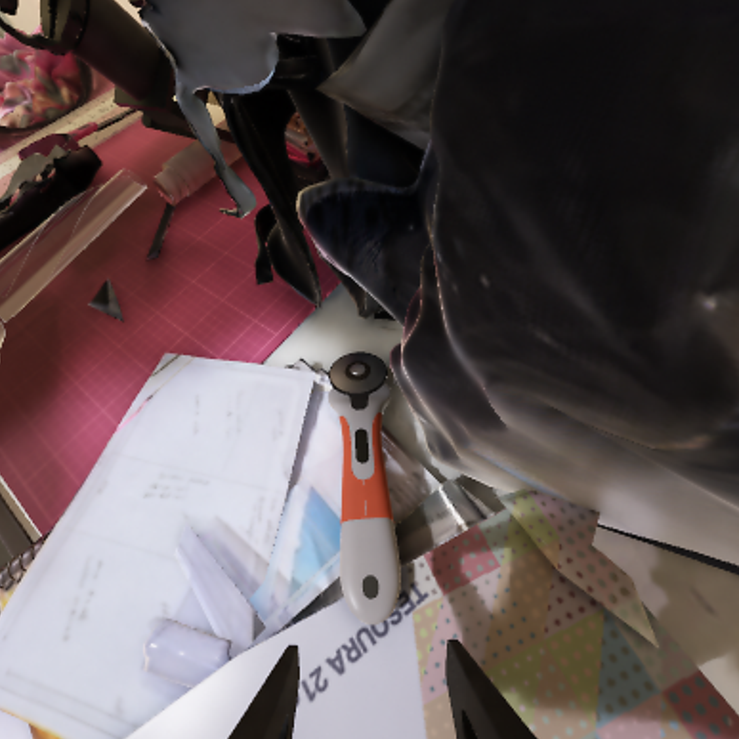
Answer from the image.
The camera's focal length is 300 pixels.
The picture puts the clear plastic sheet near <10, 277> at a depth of 0.335 m.
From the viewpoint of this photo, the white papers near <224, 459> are 0.206 m away.
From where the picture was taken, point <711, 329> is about 0.074 m away.
